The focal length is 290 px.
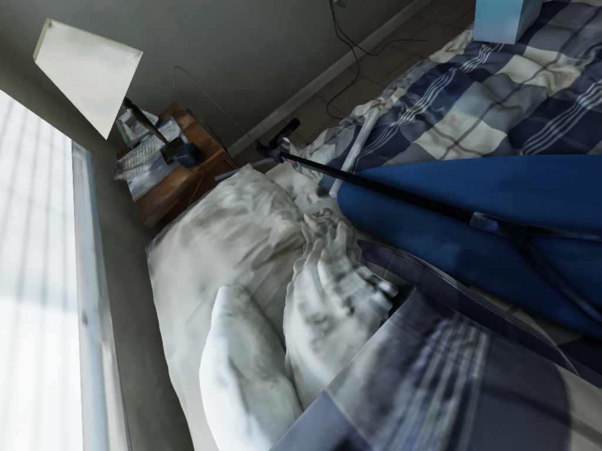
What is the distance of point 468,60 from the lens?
2.668ft

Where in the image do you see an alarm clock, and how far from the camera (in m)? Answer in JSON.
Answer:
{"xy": [191, 153], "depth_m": 1.097}

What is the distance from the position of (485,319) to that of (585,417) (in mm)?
178

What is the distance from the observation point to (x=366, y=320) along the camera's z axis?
0.419 m

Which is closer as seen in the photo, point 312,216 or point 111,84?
point 312,216

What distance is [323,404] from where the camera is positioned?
27.7 cm

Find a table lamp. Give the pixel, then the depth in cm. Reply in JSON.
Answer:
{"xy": [88, 78], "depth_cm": 86.1}

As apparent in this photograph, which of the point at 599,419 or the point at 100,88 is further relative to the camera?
the point at 100,88

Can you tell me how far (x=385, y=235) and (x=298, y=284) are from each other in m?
0.281

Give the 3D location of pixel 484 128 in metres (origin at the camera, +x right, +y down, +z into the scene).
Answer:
(0.431, -0.228, 0.683)

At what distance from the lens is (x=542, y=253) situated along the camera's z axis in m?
0.484

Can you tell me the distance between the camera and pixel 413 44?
1.963 meters

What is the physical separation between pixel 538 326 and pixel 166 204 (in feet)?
3.669

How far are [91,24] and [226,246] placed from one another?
1401 millimetres

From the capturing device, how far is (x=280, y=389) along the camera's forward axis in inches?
15.78

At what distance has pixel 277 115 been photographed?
2089 millimetres

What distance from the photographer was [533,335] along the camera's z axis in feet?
1.302

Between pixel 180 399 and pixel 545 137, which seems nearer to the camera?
pixel 180 399

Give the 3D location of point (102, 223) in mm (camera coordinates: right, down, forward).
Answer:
(-712, -7, 1044)
